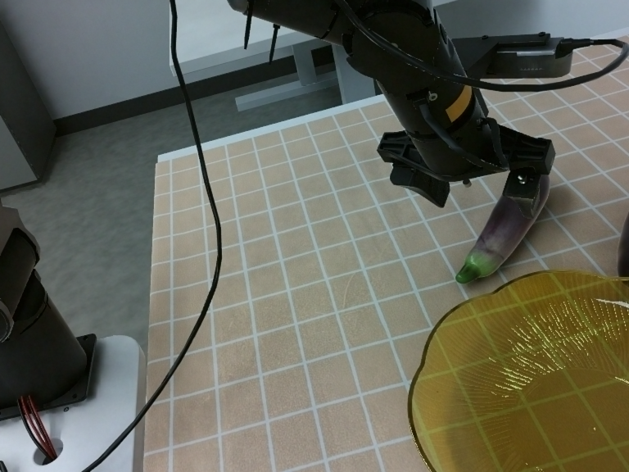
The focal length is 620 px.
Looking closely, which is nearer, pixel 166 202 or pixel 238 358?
pixel 238 358

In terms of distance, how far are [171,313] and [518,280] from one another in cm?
33.2

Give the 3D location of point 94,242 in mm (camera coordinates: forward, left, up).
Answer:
(2106, 747, -24)

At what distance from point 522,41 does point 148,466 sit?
0.439m

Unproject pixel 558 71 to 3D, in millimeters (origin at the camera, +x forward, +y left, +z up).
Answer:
(472, -185, 125)

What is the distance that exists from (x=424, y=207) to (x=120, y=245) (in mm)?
1588

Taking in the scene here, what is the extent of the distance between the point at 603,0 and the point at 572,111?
0.440 metres

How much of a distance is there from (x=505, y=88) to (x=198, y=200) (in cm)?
50.0

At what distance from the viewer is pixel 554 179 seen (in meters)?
0.665

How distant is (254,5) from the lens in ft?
1.182

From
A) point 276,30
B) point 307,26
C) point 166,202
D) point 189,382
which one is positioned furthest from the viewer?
point 166,202

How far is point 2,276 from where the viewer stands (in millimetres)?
484

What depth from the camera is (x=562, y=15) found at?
1221mm

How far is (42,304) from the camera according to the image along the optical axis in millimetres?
520

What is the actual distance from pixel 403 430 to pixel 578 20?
99.0 cm

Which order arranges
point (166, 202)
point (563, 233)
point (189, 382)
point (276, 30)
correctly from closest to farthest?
point (276, 30)
point (189, 382)
point (563, 233)
point (166, 202)

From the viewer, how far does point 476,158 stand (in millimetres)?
398

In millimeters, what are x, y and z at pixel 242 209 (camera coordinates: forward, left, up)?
(740, 87, 32)

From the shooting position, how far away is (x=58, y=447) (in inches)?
21.32

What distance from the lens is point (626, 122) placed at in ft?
2.364

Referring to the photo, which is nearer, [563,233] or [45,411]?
[45,411]

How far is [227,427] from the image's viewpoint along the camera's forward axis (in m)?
0.503

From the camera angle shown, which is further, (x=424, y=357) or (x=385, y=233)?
(x=385, y=233)
